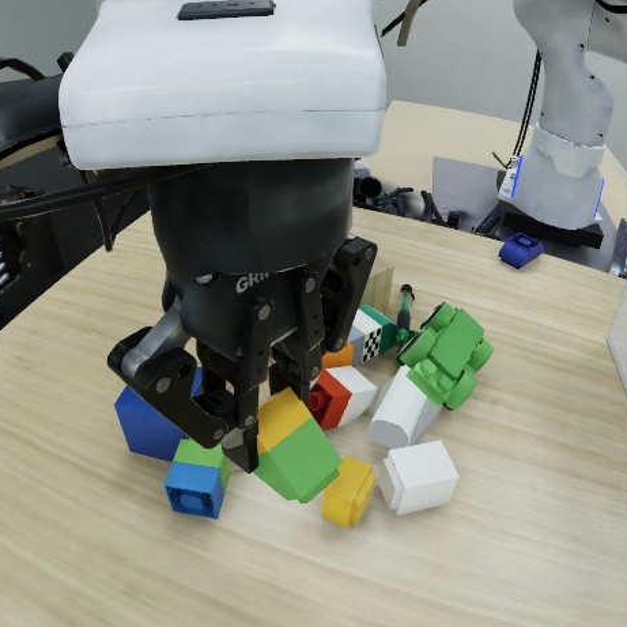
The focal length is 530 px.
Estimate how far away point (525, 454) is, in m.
0.378
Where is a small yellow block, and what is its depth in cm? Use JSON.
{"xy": [354, 494], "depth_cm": 31.6}
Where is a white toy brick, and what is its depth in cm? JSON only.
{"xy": [427, 484], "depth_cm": 32.3}
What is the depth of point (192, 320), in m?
0.181
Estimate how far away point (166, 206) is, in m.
0.158
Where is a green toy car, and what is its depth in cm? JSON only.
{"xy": [448, 358], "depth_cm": 39.4}
